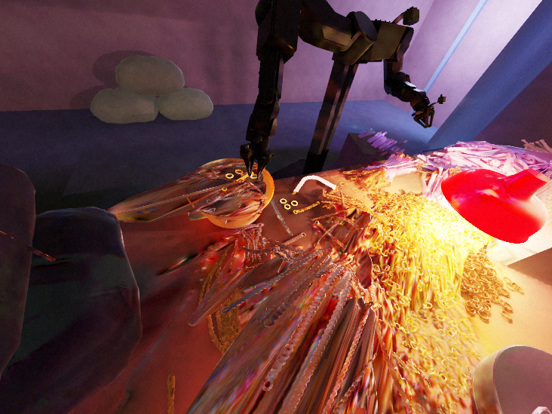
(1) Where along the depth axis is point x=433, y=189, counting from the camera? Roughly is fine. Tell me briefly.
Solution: 37 inches.
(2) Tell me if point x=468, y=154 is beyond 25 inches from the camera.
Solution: Yes
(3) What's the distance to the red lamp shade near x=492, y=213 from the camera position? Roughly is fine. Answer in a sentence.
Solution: The depth is 20 inches.
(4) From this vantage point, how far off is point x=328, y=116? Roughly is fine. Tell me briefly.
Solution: Close to 41 inches.
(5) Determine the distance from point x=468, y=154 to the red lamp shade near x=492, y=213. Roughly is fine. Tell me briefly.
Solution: Somewhere around 33 inches.
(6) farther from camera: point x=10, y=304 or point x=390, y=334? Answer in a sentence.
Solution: Point x=390, y=334, it's more distant.
